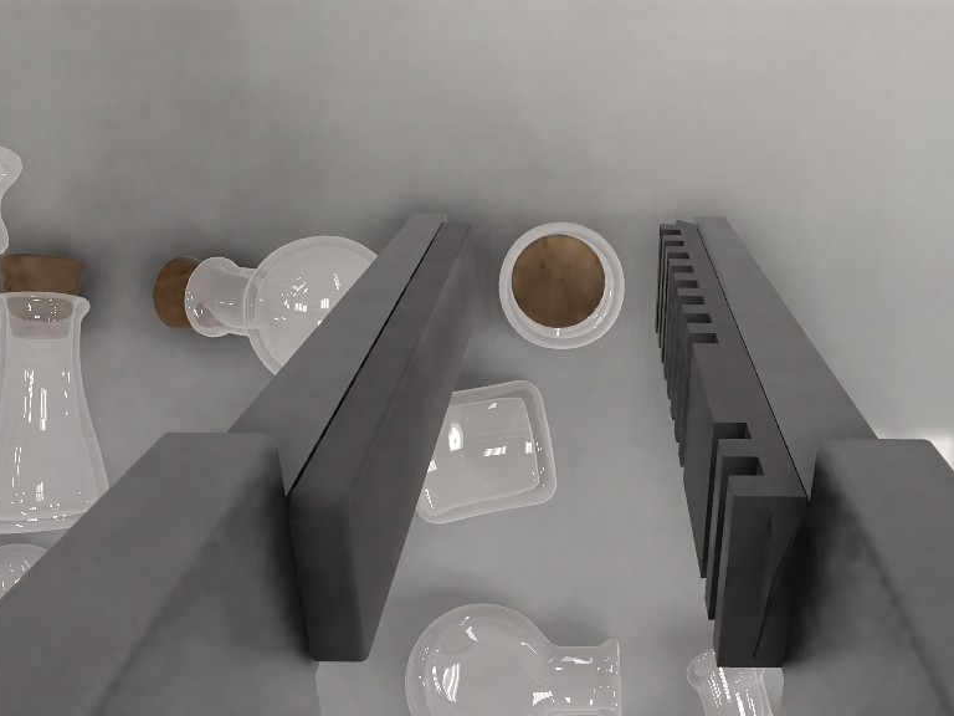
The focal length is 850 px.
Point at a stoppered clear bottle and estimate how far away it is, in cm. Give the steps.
Position in the image: (45, 397)
Opposite edges: (32, 292), (32, 532)
Size in pixels = 532 − 292 = 240 px
True size ≈ 2.8 cm
Depth = focal length × true size ÷ size in pixels = 850 × 2.8 ÷ 240 = 9.9 cm
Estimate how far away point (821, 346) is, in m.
0.11
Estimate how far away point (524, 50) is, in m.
0.11
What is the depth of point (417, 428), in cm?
6.4
